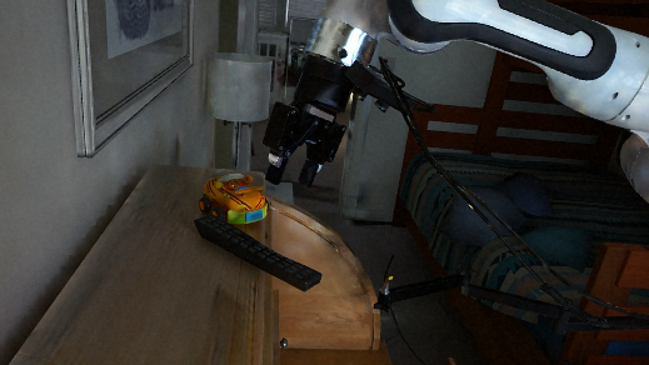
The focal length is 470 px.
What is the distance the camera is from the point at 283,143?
0.590m

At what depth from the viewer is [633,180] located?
2.104ft

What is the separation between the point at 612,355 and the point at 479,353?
2.694 ft

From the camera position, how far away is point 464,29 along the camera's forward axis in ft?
1.646

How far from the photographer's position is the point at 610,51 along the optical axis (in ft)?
1.694

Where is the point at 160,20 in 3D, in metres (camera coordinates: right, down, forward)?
(-0.372, -0.367, 1.067)

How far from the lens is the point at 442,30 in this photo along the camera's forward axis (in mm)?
503

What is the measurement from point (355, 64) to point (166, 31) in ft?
2.507

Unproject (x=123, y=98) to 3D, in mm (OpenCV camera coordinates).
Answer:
(-354, -148, 824)

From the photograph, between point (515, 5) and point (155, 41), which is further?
point (155, 41)

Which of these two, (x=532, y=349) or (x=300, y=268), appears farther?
(x=532, y=349)

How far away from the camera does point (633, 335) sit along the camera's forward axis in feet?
4.887

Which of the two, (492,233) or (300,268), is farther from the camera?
(492,233)

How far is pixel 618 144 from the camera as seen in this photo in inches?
27.31

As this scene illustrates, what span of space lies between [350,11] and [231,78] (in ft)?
4.161

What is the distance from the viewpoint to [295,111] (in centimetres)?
58.5

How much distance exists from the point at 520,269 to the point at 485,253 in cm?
23.7
